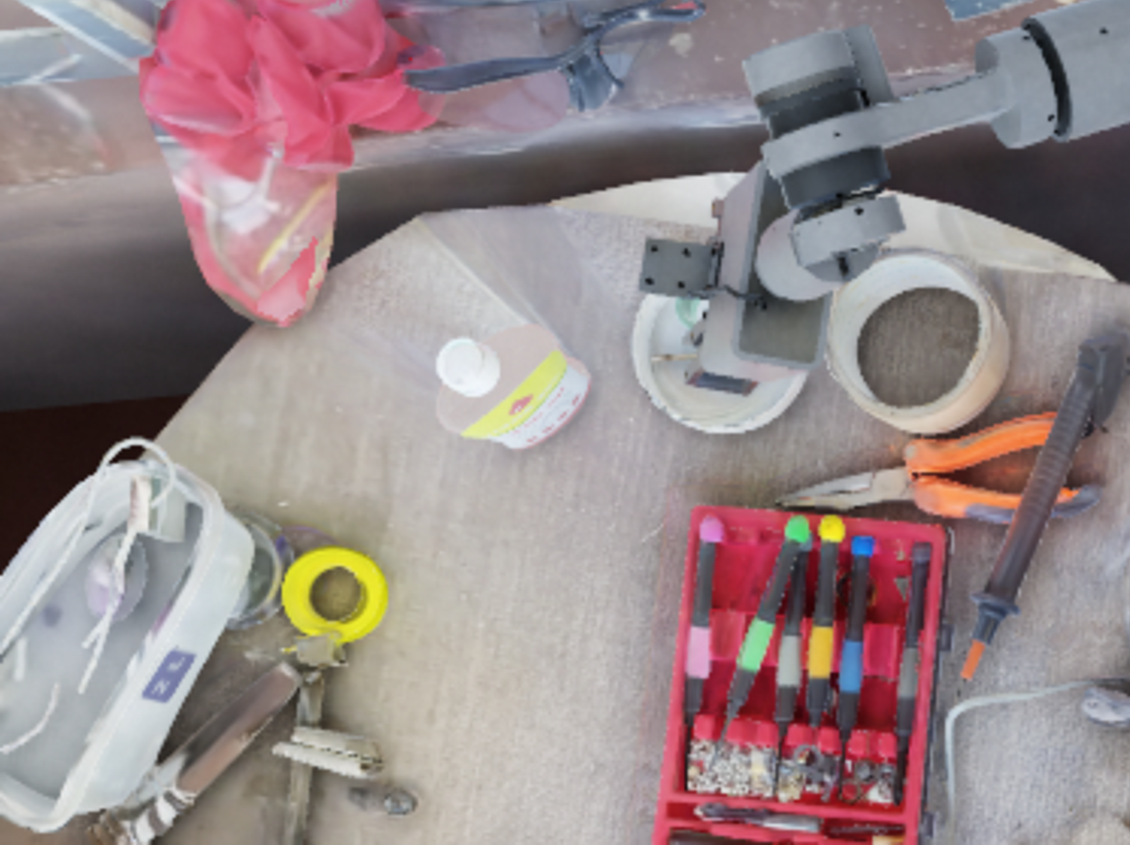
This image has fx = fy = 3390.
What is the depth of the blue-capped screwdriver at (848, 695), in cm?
175.4
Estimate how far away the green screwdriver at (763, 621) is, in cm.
174.4
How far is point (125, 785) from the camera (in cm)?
178.3
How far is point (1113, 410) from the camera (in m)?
1.766
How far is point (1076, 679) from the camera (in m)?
1.728
